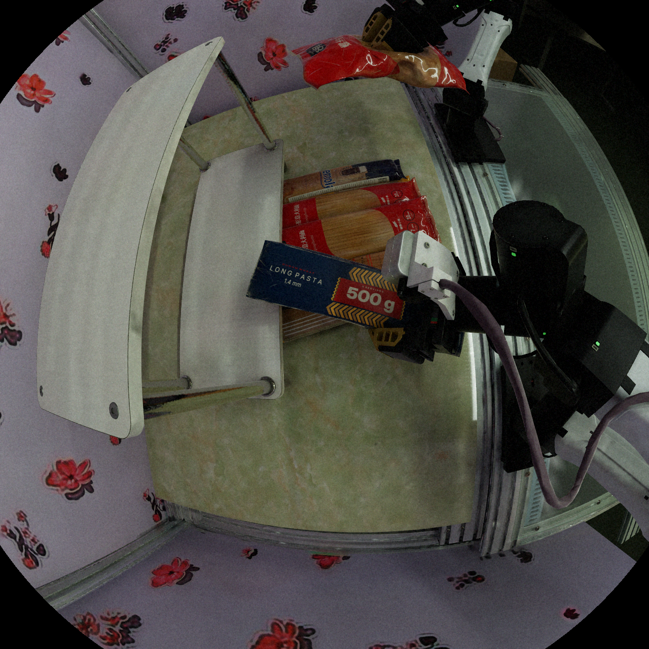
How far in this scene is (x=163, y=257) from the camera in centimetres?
56.8

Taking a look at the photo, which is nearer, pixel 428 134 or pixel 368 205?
pixel 368 205

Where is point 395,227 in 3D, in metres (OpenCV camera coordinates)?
(0.115, -0.157, 0.410)

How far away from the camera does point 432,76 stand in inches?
8.61

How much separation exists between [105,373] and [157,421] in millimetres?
470

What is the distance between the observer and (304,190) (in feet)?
1.559

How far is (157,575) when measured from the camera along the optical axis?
0.296m

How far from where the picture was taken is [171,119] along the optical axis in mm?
173

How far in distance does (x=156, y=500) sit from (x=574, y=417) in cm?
83.6

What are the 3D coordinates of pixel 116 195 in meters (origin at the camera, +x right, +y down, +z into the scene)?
(-0.185, -0.114, 0.170)

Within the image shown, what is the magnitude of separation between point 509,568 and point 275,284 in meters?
0.648

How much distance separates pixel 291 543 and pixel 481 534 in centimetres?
41.5

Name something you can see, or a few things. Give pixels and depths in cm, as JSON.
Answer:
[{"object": "red macaroni bag", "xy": [409, 70], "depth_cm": 22.4}]

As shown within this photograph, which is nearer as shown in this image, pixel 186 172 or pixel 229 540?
pixel 229 540

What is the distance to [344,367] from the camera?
451mm

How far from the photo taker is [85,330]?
15.4 centimetres

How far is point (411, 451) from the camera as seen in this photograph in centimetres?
40.6

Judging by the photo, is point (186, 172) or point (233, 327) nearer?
point (233, 327)
